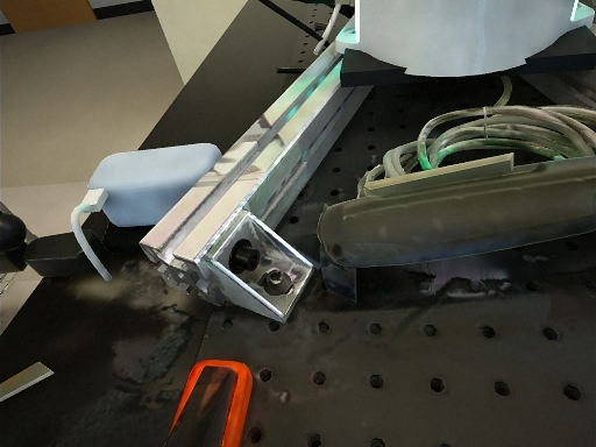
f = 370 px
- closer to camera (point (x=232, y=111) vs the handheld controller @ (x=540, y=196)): handheld controller @ (x=540, y=196)
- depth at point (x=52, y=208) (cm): 159.2
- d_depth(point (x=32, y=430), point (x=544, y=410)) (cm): 4.1
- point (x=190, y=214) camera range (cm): 20.2
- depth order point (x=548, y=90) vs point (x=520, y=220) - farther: point (x=548, y=90)
